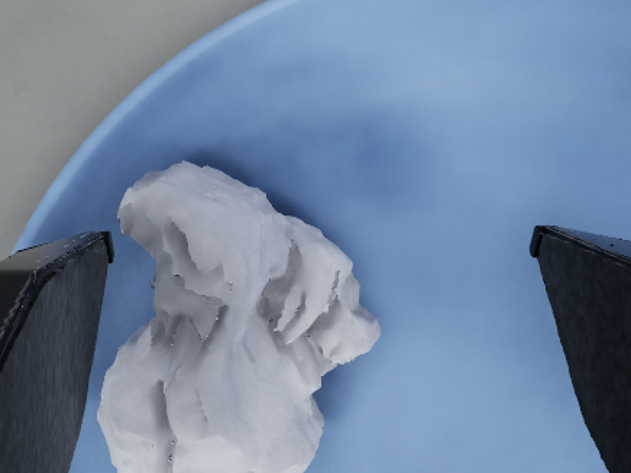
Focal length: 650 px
Should the hand be moved left or right to match up with pixel (381, 288)? right
After a 4 cm push forward along its pointing axis, is the end effector still shy of pixel (429, 321)? Yes or no? no
Relative to my fingertips, how far to the side is pixel (429, 321) (cm)? 2.5 cm to the right
What's the camera depth reading for pixel (381, 288) (cm)? 14.1 cm
